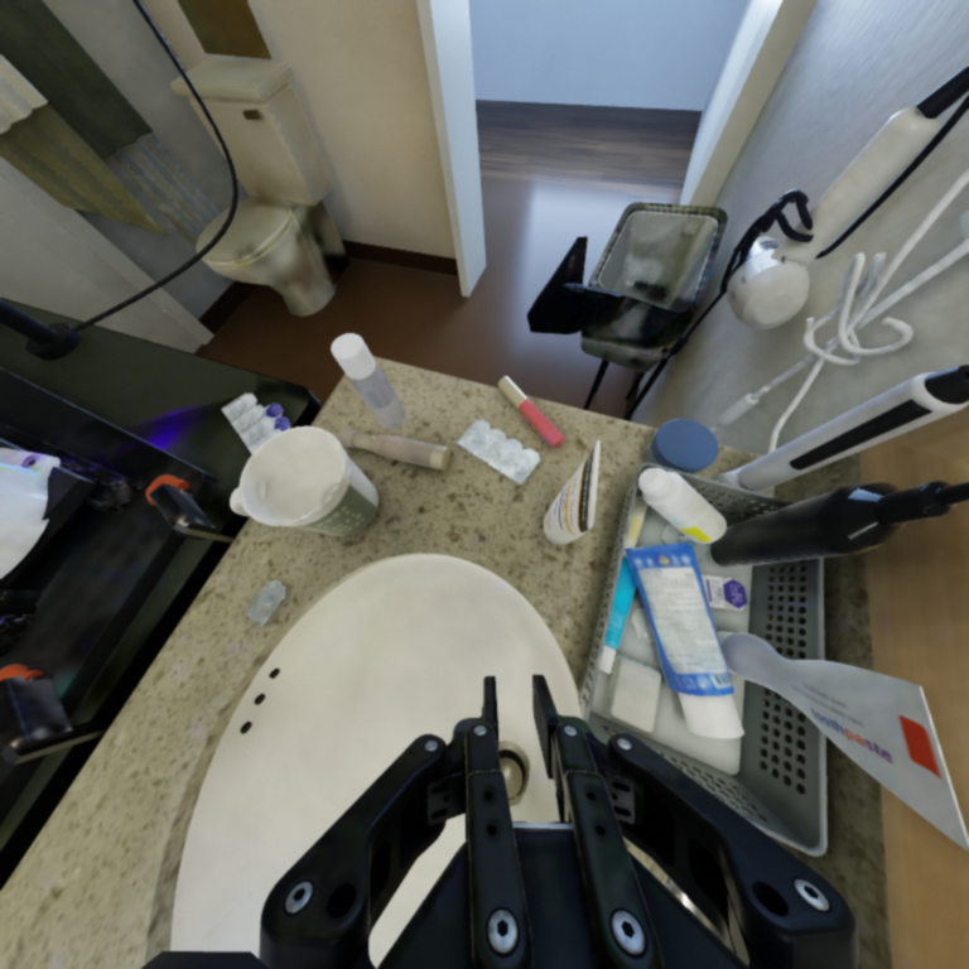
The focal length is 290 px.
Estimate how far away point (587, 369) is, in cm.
144.0
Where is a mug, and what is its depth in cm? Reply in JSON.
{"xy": [300, 458], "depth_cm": 29.4}
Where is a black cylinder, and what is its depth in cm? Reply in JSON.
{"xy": [854, 512], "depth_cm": 17.5}
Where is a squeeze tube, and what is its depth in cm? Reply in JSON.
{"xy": [679, 592], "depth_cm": 25.8}
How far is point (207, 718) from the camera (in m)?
0.277
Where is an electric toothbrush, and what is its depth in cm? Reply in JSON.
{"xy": [792, 461], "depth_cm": 24.2}
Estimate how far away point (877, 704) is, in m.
0.139
